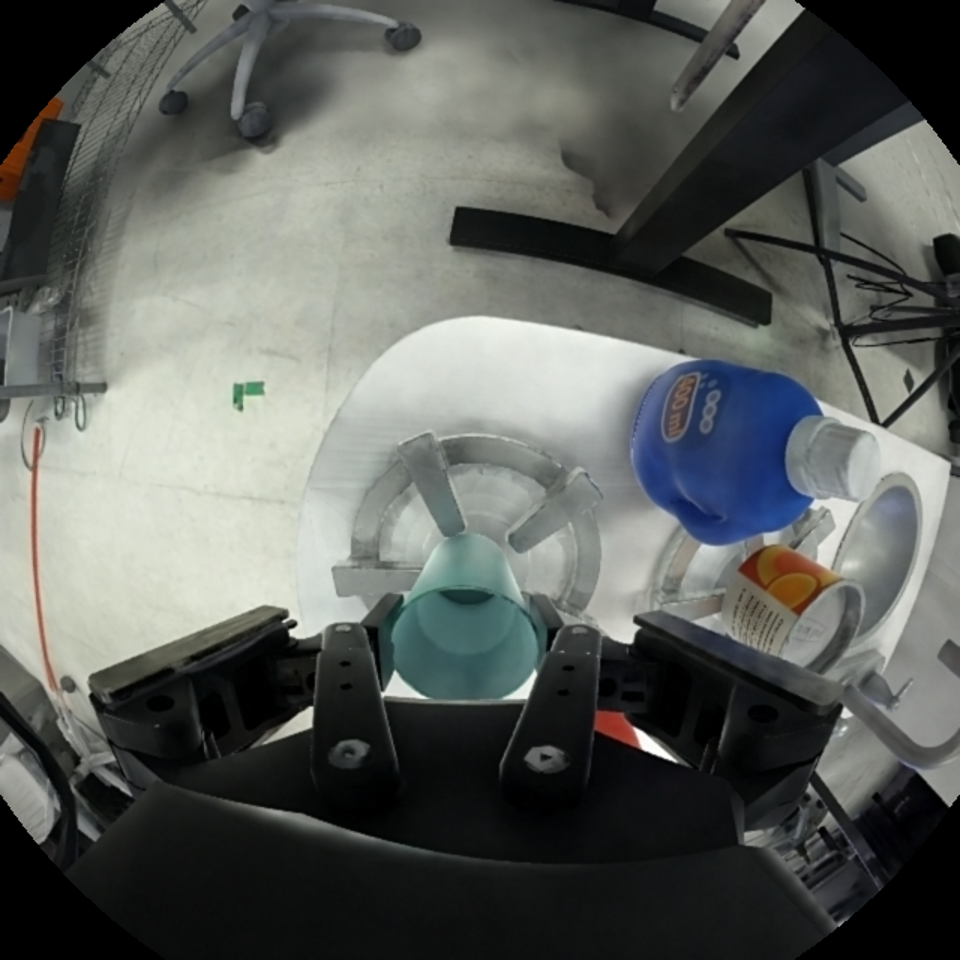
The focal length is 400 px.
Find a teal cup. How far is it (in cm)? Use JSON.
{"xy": [465, 626], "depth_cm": 16.8}
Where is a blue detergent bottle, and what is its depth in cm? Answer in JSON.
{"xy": [713, 419], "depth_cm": 11.9}
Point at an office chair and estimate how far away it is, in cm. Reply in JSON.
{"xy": [398, 39], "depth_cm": 43.0}
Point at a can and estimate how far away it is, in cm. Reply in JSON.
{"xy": [788, 585], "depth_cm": 14.4}
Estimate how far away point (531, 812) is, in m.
0.037
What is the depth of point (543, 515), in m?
0.177
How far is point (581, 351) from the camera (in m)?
0.186
